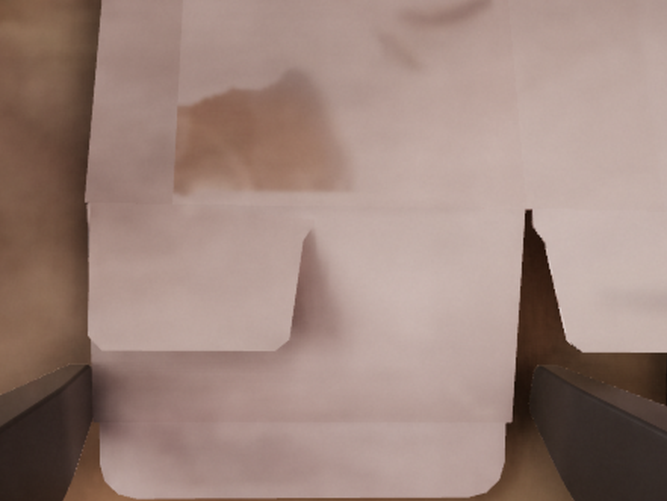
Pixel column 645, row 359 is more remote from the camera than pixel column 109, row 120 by 2.1 cm.
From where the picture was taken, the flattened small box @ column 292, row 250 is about 10.0 cm away.
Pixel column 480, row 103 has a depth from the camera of 10.9 cm.
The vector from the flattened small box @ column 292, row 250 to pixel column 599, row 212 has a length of 5.9 cm.
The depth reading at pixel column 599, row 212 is 10.8 cm.
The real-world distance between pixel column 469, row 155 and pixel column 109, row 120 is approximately 6.9 cm.
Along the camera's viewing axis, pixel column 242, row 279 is 9.8 cm out.
